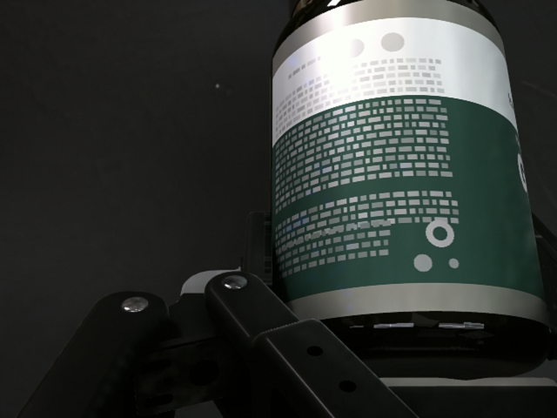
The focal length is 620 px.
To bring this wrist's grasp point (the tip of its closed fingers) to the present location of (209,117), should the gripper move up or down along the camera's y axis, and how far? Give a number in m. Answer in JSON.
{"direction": "up", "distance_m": 0.043}

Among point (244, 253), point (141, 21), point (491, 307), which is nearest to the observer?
point (491, 307)

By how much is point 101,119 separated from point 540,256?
16.3 cm

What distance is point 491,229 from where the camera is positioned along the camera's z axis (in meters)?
0.124

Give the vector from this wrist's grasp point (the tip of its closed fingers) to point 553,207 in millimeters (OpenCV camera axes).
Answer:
(88, -7, 90)

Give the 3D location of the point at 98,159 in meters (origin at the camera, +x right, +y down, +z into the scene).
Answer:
(-0.067, -0.018, 0.228)

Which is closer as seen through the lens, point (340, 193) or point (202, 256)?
point (340, 193)

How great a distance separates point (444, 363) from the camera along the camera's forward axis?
129 millimetres

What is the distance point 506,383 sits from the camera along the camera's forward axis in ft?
0.324

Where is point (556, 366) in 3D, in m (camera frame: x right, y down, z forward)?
(0.108, 0.061, 0.240)

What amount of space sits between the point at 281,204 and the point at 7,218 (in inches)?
4.75

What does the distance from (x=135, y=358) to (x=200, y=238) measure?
4.89 inches

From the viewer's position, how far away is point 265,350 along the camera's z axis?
96 mm

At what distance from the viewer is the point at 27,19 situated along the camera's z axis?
0.786 feet

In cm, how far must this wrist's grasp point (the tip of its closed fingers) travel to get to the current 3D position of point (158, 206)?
9.3

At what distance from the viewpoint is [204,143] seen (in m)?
0.239

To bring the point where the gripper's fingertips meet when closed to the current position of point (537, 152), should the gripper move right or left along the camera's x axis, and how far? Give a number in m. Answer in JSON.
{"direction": "right", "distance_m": 0.084}

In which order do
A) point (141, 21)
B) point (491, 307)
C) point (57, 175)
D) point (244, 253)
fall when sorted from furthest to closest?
1. point (141, 21)
2. point (57, 175)
3. point (244, 253)
4. point (491, 307)

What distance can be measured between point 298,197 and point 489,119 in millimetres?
46

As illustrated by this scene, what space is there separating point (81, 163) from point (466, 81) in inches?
5.75

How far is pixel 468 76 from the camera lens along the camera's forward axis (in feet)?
0.451

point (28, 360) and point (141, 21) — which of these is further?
point (141, 21)

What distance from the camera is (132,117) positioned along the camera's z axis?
236 millimetres

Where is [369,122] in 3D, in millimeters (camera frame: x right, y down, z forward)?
(19, -19, 132)

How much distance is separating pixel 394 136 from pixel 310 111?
0.022 metres

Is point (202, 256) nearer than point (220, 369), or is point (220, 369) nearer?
point (220, 369)

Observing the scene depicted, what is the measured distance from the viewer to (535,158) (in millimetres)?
267
